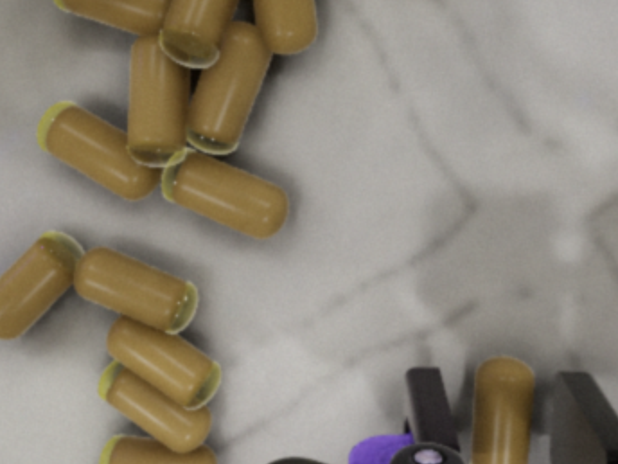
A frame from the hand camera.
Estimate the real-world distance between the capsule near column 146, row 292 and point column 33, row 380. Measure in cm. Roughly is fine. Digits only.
4
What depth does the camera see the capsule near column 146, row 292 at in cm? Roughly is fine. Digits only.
17
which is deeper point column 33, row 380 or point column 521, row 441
point column 33, row 380
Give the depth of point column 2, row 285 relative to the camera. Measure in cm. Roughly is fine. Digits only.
17
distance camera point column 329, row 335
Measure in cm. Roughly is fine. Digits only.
17
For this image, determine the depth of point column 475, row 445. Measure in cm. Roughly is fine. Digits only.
16
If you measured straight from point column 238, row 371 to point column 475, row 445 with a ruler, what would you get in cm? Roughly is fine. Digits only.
6
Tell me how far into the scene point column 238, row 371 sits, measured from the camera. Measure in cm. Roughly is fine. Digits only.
18
